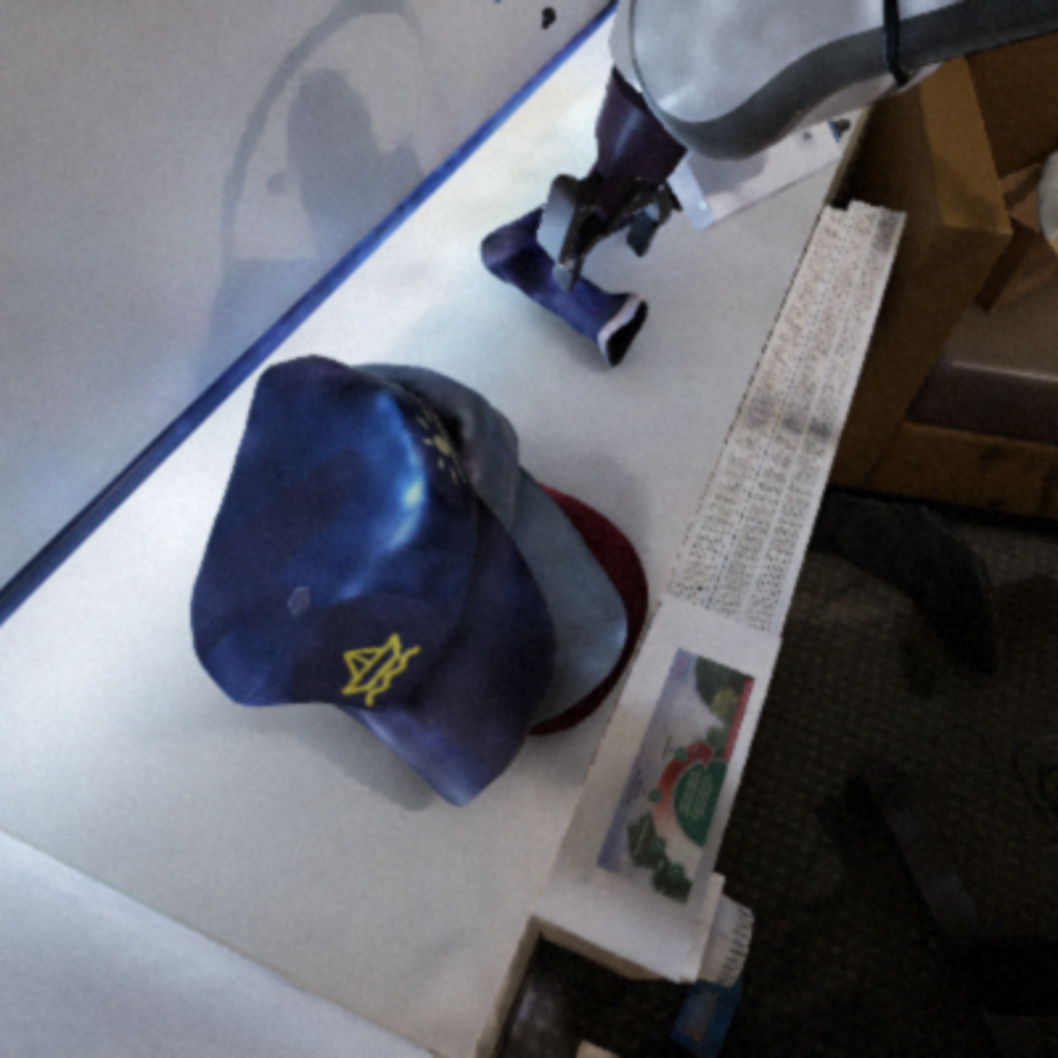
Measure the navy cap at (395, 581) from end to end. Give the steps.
Physical span ≈ 20.7 cm
Endpoints: (222, 499), (557, 658)
Apparent span = √((557 - 222)² + (658 - 499)²) = 371 px
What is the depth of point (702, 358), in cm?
65.0
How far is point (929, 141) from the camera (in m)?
1.06
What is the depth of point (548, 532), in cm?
49.5
